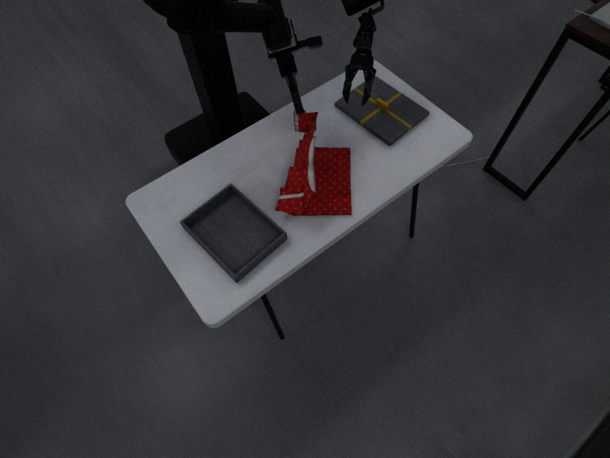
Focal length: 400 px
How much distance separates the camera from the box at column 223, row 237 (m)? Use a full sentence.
Judging by eye, the box at column 223, row 237 is 1.35 m from the camera.
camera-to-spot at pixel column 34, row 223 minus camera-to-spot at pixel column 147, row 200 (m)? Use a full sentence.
Relative to the camera, the spot at pixel column 34, row 223 is deeper than the spot at pixel column 147, row 200 by 0.84 m.
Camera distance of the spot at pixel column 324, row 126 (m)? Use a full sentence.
Measured from the camera, the spot at pixel column 324, row 126 is 1.59 m away.
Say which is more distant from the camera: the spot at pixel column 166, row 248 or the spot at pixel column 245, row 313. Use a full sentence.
Looking at the spot at pixel column 166, row 248 and the spot at pixel column 245, row 313, the one further back is the spot at pixel column 245, row 313.
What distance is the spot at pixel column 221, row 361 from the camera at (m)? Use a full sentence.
The spot at pixel column 221, row 361 lies at roughly 1.89 m from the camera.
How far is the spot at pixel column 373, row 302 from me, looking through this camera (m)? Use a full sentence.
The z-distance from the camera to the spot at pixel column 373, row 302 is 2.01 m.
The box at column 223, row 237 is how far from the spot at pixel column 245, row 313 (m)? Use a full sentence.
From the spot at pixel column 245, row 313 to the box at column 223, row 237 it is 0.75 m.
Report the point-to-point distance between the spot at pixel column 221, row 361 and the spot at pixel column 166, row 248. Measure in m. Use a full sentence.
The distance of the spot at pixel column 221, row 361 from the spot at pixel column 166, row 248 is about 0.78 m.
